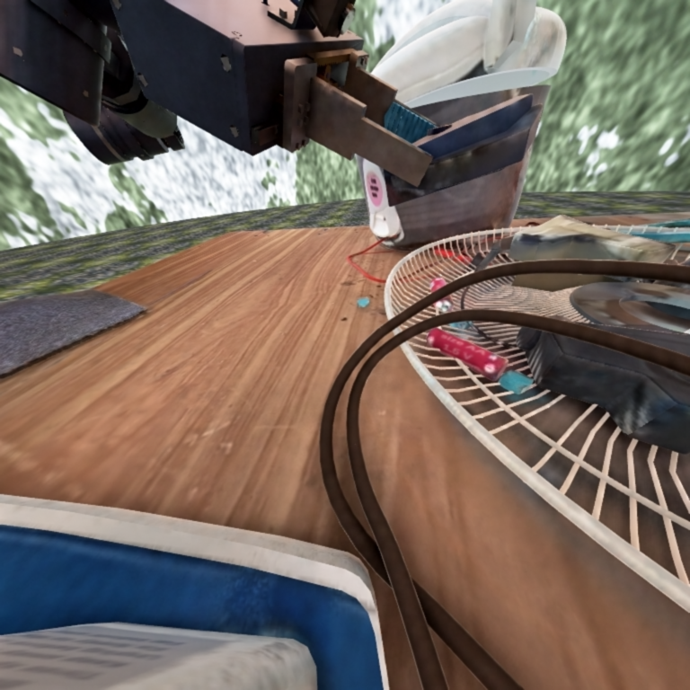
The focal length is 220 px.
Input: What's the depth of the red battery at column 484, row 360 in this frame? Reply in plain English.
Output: Roughly 0.118 m from the viewpoint.
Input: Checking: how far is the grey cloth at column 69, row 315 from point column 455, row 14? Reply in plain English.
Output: That's roughly 0.462 m.
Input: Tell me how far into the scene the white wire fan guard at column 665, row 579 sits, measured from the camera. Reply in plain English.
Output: Roughly 0.042 m from the viewpoint.
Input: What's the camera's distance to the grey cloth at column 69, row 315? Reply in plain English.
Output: The grey cloth at column 69, row 315 sits about 0.228 m away.
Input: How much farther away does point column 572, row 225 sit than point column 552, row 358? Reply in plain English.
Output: About 0.062 m further away.
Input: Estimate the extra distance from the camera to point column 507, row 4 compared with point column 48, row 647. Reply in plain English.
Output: Close to 0.133 m.
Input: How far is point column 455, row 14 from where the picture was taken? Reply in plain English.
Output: It's roughly 0.187 m from the lens.
